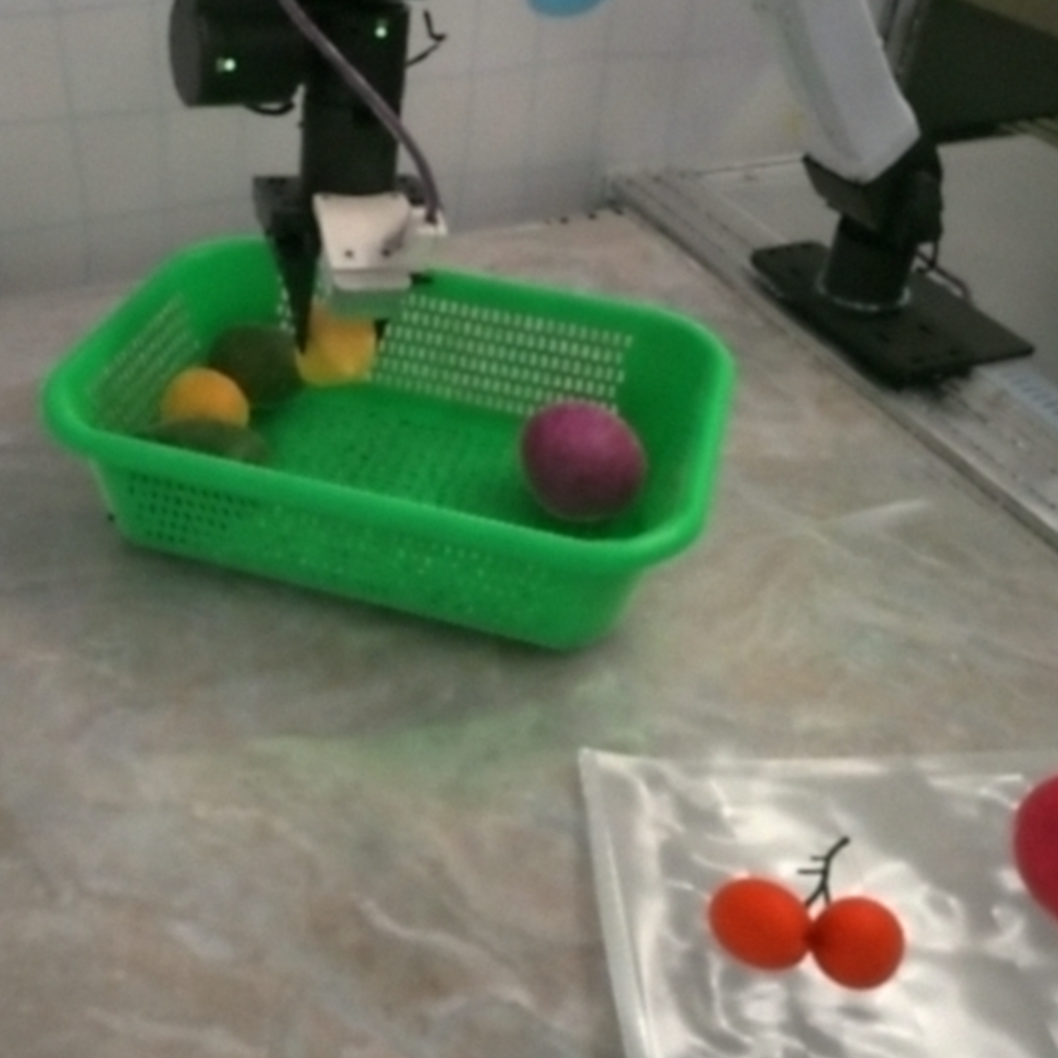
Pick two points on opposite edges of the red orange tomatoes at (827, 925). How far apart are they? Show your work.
True size: about 6.4 cm
Edges: (737, 960), (882, 904)
Size in pixels = sqrt((882 - 737)^2 + (960 - 904)^2) = 155 px
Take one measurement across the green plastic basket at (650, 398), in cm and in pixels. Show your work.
True size: about 37.4 cm
Edges: (55, 367), (710, 498)
Size in pixels = sqrt((710 - 55)^2 + (498 - 367)^2) = 668 px
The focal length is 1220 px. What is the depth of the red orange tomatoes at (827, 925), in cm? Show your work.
Distance from the camera = focal length * true size / size in pixels = 1220 * 6.4 / 155 = 50.4 cm
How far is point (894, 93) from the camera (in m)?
0.826
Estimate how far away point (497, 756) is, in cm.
61.8
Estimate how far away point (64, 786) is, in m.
0.595
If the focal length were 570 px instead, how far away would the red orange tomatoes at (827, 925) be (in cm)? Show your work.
Distance from the camera = focal length * true size / size in pixels = 570 * 6.4 / 155 = 23.5 cm
